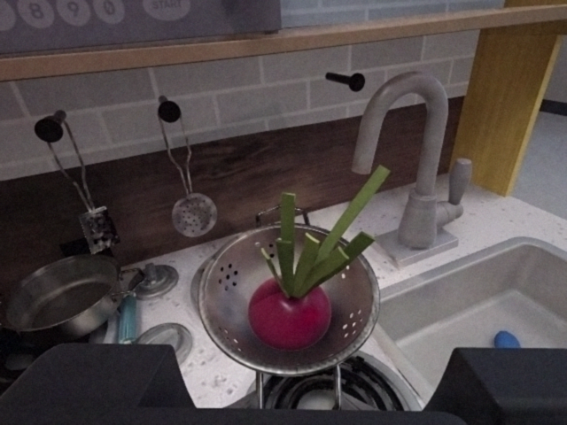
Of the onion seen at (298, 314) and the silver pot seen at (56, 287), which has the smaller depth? The onion.
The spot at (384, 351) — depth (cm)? About 27.4 centimetres.
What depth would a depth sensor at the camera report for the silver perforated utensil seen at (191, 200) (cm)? About 34.0 centimetres.
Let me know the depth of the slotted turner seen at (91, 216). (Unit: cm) About 31.7 centimetres.
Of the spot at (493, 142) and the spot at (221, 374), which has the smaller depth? The spot at (221, 374).
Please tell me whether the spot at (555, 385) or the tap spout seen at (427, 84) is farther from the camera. The tap spout seen at (427, 84).
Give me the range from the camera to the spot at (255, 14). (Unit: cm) About 19.3 centimetres.
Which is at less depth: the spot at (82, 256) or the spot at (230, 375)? The spot at (230, 375).
